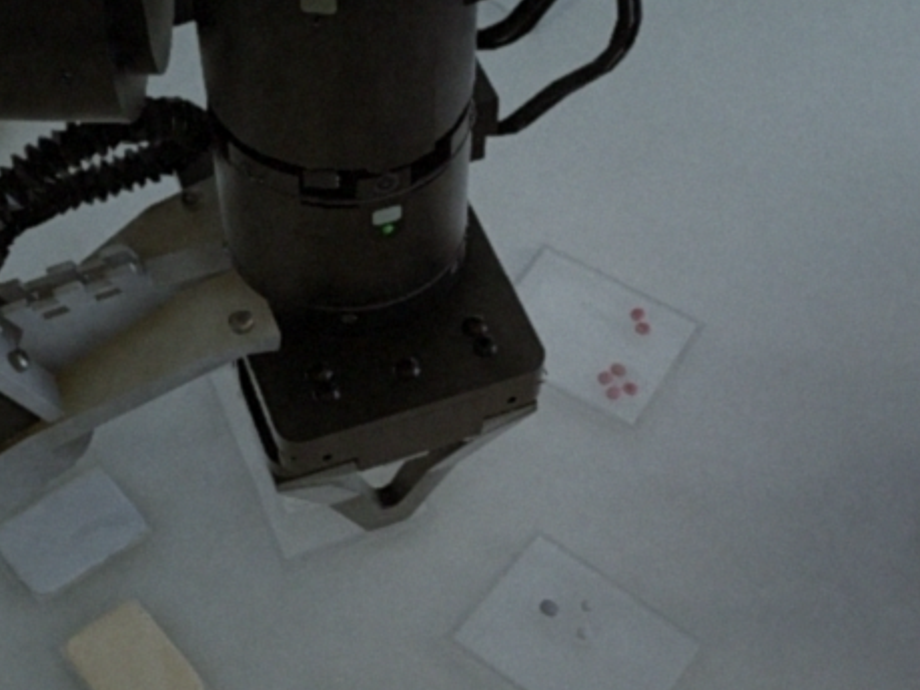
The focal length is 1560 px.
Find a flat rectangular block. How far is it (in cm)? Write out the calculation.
Pixel: (55, 540)
Endpoints: (6, 574), (129, 493)
Apparent size = √((129 - 6)² + (574 - 493)²) = 147 px
True size ≈ 4.0 cm
Depth = focal length · true size / apparent size = 1560 · 4.0 / 147 = 42.4 cm
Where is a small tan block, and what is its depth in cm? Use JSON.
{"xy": [143, 686], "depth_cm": 41.7}
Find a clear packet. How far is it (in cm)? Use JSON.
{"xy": [528, 608], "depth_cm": 44.1}
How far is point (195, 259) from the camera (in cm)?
36.2
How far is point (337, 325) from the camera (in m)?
0.356
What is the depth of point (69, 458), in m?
0.376
